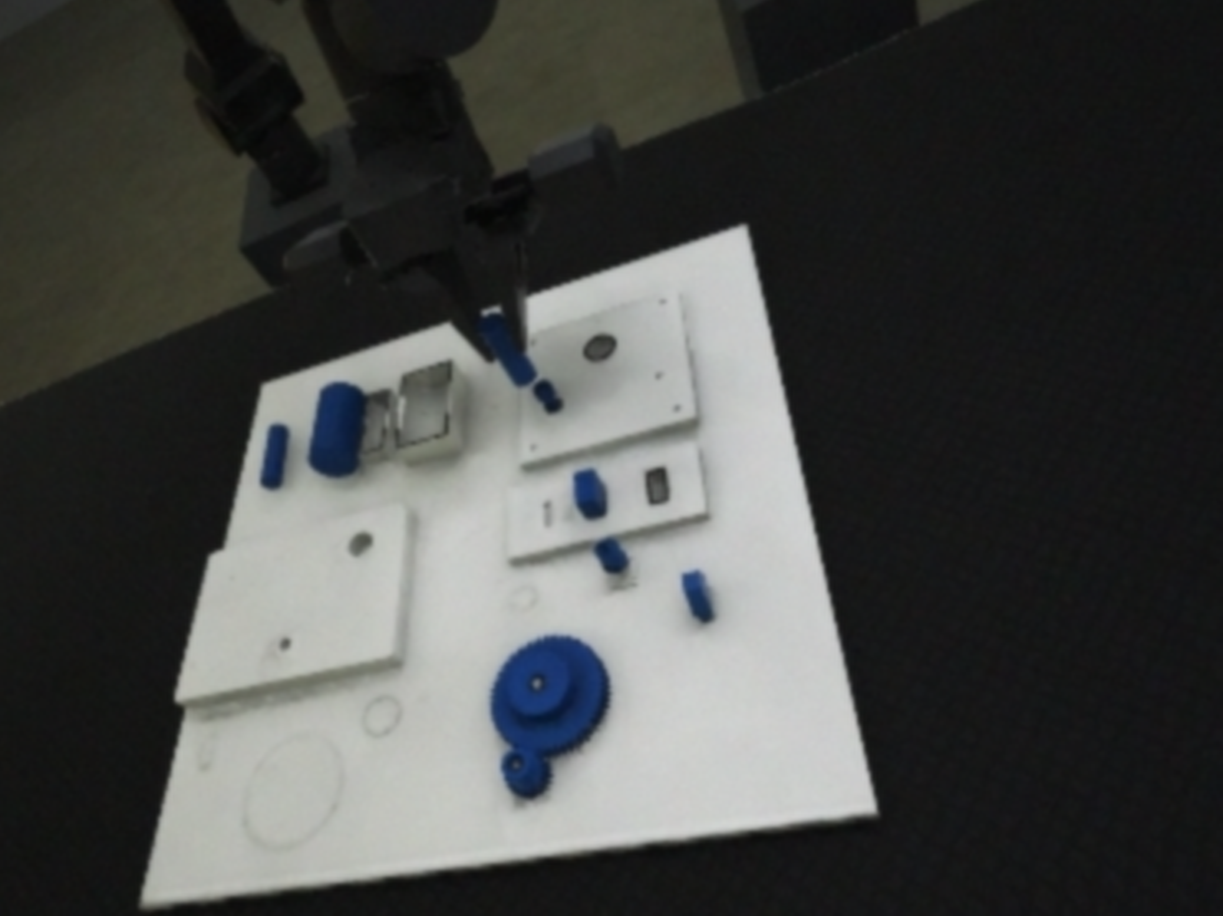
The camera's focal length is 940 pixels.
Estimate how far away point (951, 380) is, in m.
0.495
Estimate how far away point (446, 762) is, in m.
0.478
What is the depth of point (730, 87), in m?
2.009
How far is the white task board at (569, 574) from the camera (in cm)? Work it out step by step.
Physical size ≈ 37.9 cm
Endpoints: (184, 660), (813, 521)
Size in pixels = √((813 − 184)² + (660 − 521)²) = 644 px
Depth = focal length × physical size / size in pixels = 940 × 37.9 / 644 = 55.3 cm
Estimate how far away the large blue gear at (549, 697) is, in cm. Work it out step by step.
Physical size ≈ 6.1 cm
Endpoints: (506, 741), (594, 652)
Size in pixels = √((594 − 506)² + (741 − 652)²) = 125 px
Depth = focal length × physical size / size in pixels = 940 × 6.1 / 125 = 45.9 cm
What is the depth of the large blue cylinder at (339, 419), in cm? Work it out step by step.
Physical size ≈ 6.6 cm
Endpoints: (330, 477), (345, 382)
Size in pixels = √((345 − 330)² + (477 − 382)²) = 96 px
Depth = focal length × physical size / size in pixels = 940 × 6.6 / 96 = 64.6 cm
